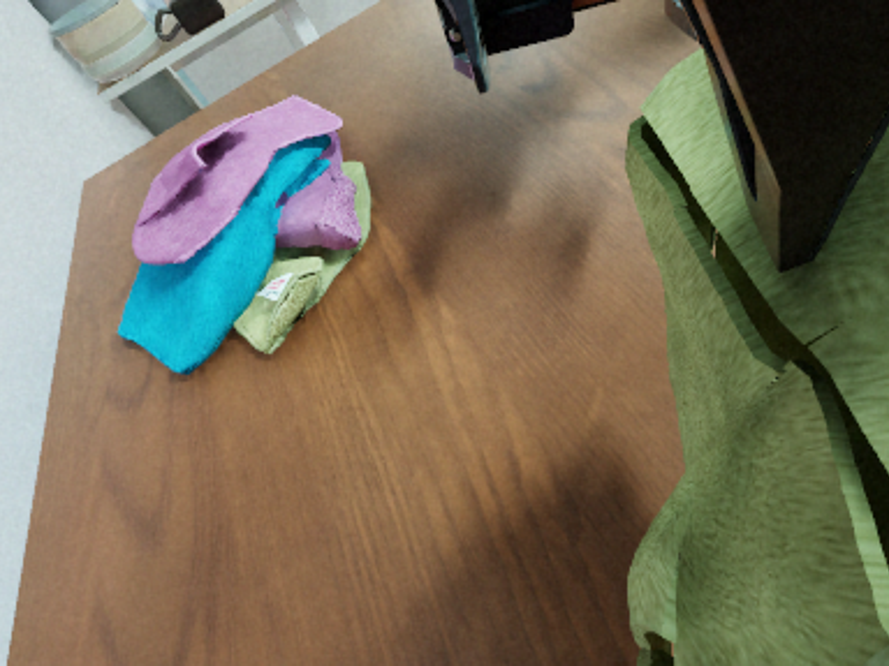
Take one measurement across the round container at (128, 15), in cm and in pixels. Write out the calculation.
Physical size: about 15.7 cm
Edge pixels: (69, 53), (141, 13)
Size in pixels = sqrt((141 - 69)^2 + (53 - 13)^2) = 82 px
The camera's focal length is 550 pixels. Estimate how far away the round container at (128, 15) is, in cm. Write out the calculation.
Depth = focal length * physical size / size in pixels = 550 * 15.7 / 82 = 105.3 cm
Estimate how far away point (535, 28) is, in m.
0.307
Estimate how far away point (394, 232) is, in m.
0.469
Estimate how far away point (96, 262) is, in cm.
63.8
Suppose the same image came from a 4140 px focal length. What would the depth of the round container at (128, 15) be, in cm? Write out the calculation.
Depth = focal length * physical size / size in pixels = 4140 * 15.7 / 82 = 792.7 cm
